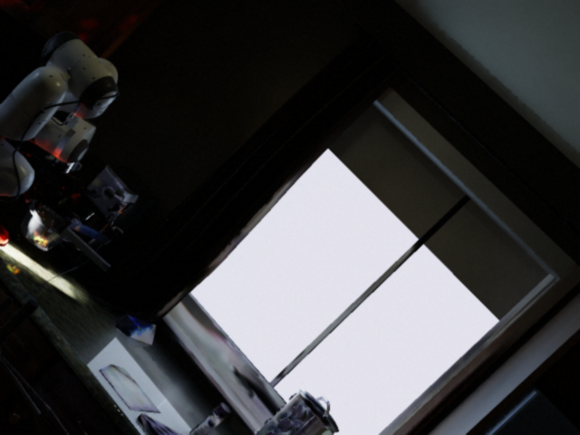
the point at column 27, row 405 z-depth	2.14 metres.
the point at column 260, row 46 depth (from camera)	2.80 metres.
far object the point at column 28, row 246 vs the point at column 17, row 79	The point at column 17, row 79.
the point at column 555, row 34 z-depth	1.79 metres.
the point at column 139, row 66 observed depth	2.90 metres.
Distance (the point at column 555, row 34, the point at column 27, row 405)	1.76 metres.
